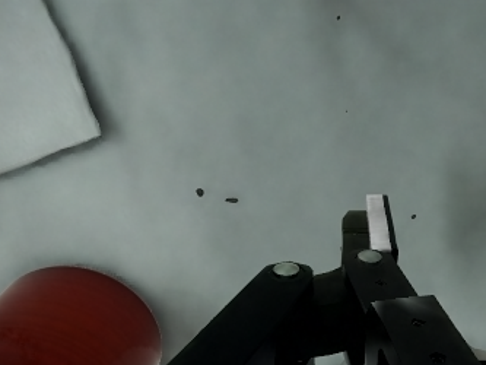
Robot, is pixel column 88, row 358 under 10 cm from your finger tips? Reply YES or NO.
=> NO.
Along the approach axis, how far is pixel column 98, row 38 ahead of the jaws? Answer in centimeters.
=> Approximately 6.5 cm.
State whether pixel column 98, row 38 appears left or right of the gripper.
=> Left.
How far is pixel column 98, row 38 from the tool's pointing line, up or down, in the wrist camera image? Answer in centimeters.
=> 4.7 cm up.
